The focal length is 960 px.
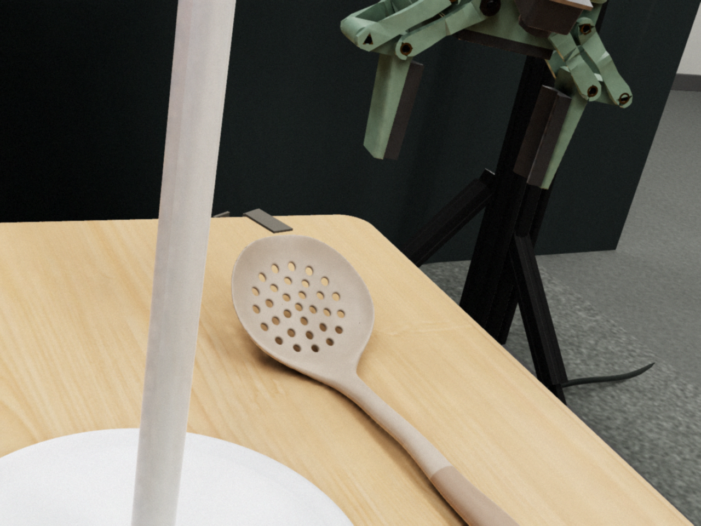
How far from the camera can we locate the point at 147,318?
630mm

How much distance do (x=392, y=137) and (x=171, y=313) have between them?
17.4 cm

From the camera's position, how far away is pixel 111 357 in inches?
22.89

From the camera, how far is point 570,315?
2166 mm

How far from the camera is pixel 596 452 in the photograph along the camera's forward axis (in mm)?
589

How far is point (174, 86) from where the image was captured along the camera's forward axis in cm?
32.1

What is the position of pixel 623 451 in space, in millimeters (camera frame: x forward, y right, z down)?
(1710, 488, 337)

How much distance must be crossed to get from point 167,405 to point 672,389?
175.0 centimetres

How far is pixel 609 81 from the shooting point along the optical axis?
1.613ft

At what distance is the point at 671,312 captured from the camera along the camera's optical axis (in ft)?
7.505

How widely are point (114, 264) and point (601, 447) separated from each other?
35.7 centimetres

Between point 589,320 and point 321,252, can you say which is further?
point 589,320

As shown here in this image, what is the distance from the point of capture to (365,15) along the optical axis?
0.474 meters

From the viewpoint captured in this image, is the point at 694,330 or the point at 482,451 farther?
the point at 694,330

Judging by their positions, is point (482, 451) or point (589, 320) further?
point (589, 320)

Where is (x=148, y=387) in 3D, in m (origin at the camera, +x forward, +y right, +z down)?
(0.369, -0.078, 0.048)

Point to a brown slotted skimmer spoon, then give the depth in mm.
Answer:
(480, 507), 492 mm

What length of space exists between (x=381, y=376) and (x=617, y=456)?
15.5 cm
